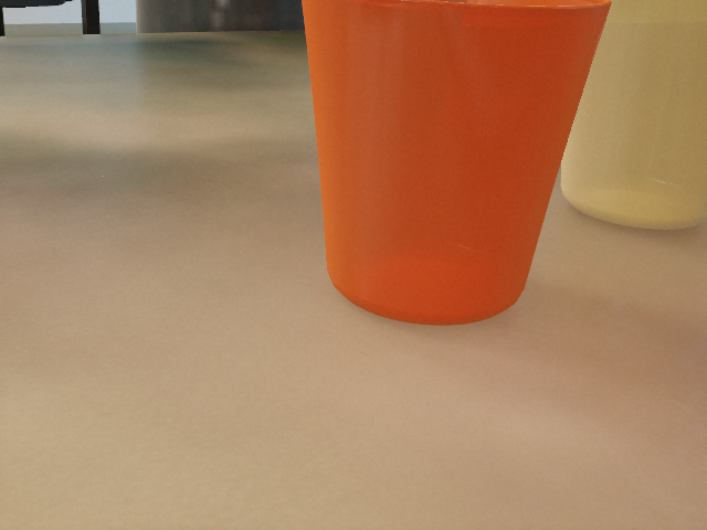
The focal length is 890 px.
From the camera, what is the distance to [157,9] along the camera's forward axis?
0.756 metres

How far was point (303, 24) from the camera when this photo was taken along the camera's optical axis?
2.552 ft

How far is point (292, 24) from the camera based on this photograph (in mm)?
767

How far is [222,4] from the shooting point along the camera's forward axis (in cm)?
73.6

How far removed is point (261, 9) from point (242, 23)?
0.020 metres

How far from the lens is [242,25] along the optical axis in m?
0.745

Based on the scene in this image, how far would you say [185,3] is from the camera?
0.740 metres

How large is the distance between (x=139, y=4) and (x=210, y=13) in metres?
0.081

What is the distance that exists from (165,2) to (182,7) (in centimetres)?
1.8

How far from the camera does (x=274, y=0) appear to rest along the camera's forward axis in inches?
29.43

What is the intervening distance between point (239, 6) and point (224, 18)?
0.051 feet

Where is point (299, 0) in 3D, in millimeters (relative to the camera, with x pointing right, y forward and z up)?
(-46, 766, 228)

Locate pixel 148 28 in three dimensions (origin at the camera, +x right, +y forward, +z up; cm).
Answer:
(-17.8, 77.1, 20.6)

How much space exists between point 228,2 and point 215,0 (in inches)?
0.40

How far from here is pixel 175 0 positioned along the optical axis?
742mm

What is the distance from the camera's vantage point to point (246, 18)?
29.27 inches

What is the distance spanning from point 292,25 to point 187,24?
0.089 metres

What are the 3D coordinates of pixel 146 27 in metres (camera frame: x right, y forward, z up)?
(-0.181, 0.774, 0.208)
